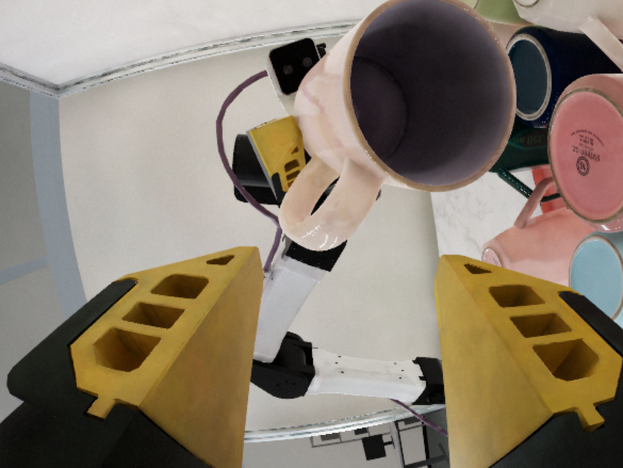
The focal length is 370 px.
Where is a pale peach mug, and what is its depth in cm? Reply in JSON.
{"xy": [396, 98], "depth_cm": 25.5}
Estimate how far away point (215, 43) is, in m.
0.806
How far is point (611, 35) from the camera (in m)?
0.181
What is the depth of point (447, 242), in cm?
78.7
